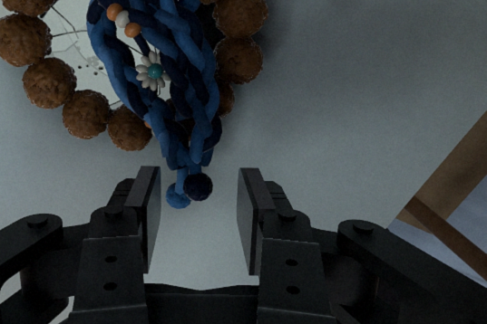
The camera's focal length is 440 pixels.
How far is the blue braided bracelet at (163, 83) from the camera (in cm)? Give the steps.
Real span ≈ 3.8 cm
Edges: (123, 103), (215, 59)
Span in the image = √((215 - 123)² + (103 - 59)²) = 102 px
Depth = focal length · real span / span in the image = 440 · 3.8 / 102 = 16.4 cm
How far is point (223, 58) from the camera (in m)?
0.162
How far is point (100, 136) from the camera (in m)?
0.192
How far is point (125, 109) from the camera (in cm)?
16.9
